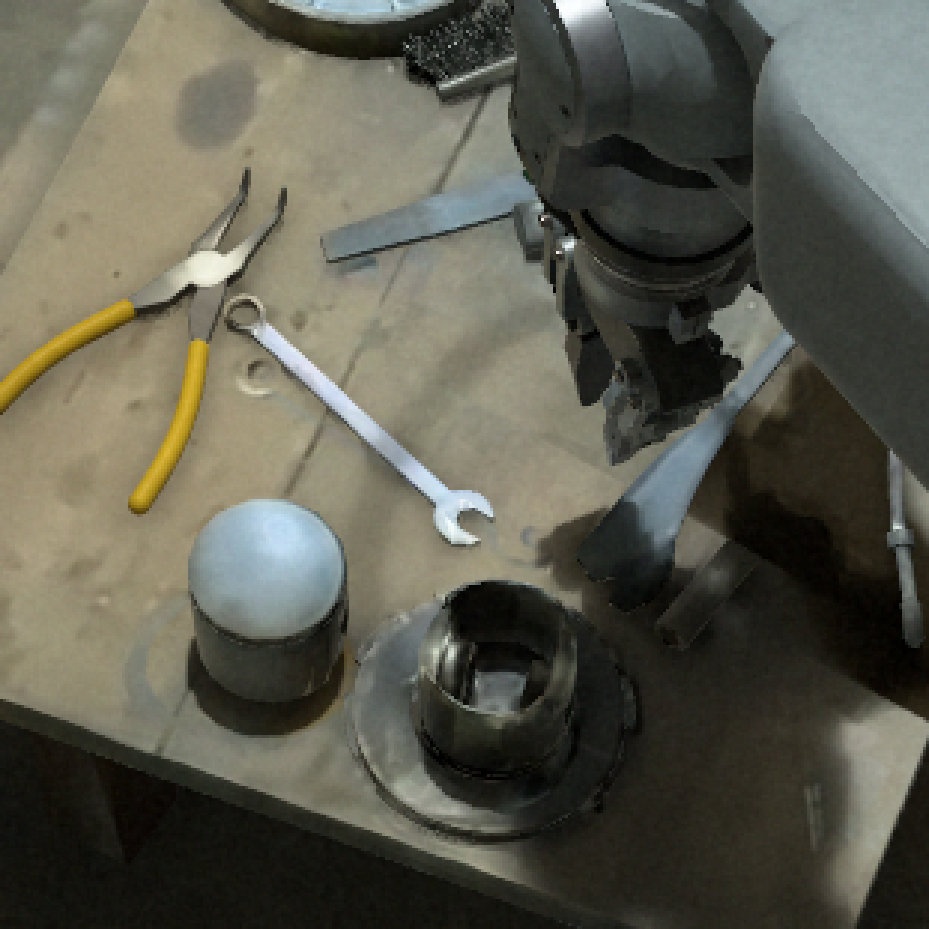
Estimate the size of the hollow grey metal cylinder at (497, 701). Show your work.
Physical size ≈ 7.8 cm
Opposite edges: (497, 580), (497, 782)
Apparent size = 782 - 580 = 202 px
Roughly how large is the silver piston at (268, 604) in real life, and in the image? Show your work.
Physical size ≈ 7.9 cm
Opposite edges: (268, 498), (268, 701)
Apparent size = 701 - 498 = 203 px
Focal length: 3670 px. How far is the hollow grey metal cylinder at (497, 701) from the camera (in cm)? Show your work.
Distance = focal length × physical size / apparent size = 3670 × 7.8 / 202 = 141.7 cm
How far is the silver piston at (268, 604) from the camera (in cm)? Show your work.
Distance = focal length × physical size / apparent size = 3670 × 7.9 / 203 = 142.8 cm
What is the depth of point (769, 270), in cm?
106.7
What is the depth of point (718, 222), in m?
1.175
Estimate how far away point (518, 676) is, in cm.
140.5
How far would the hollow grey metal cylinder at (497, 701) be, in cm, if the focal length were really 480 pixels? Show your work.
Distance = focal length × physical size / apparent size = 480 × 7.8 / 202 = 18.5 cm
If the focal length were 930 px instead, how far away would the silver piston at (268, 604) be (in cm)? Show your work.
Distance = focal length × physical size / apparent size = 930 × 7.9 / 203 = 36.2 cm
